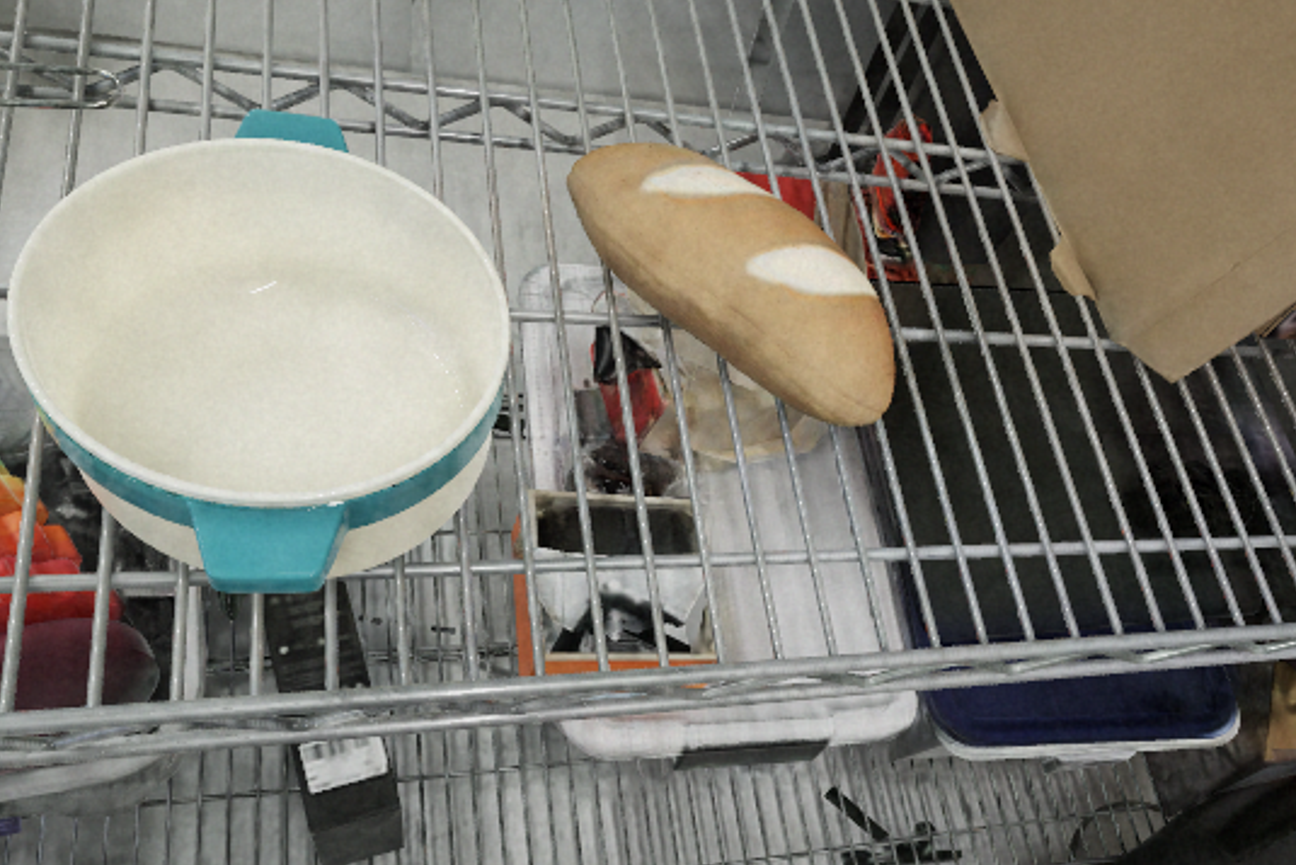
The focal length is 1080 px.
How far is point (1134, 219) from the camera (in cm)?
48.6
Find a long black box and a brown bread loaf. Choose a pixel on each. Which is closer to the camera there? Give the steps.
Long black box: at (362, 781), depth ~ 74.5 cm
Brown bread loaf: at (827, 330), depth ~ 37.3 cm
Compare the depths: 37.3 < 74.5
Closer: brown bread loaf
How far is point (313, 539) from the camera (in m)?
0.28
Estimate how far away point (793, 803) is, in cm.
111.6
